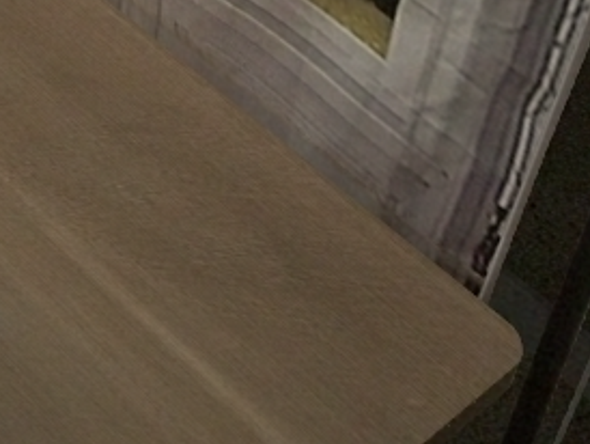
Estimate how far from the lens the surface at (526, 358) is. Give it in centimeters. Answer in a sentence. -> In this image, the depth of the surface at (526, 358) is roughly 204.9 centimeters.
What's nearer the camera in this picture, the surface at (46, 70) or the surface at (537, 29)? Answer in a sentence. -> Out of the surface at (46, 70) and the surface at (537, 29), closest to the camera is the surface at (537, 29).
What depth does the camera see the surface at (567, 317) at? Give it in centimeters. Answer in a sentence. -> The estimated depth of the surface at (567, 317) from the camera is 102.4 centimeters.
